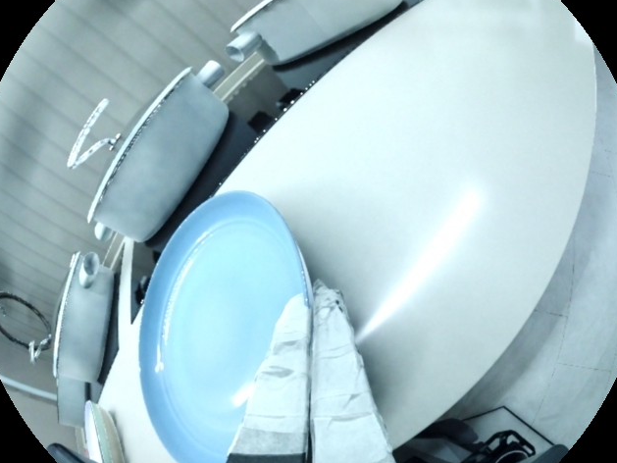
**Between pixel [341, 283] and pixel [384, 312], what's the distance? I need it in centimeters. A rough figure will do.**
Straight line: 3 centimeters.

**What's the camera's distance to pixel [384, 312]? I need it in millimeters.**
Approximately 100 millimeters.

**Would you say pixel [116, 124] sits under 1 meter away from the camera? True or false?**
True.

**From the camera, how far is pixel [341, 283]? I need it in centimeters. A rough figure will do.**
Looks like 12 centimeters.

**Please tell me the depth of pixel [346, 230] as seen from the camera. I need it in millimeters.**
Around 132 millimeters.

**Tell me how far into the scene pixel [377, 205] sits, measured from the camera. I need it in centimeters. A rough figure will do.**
13 centimeters from the camera.

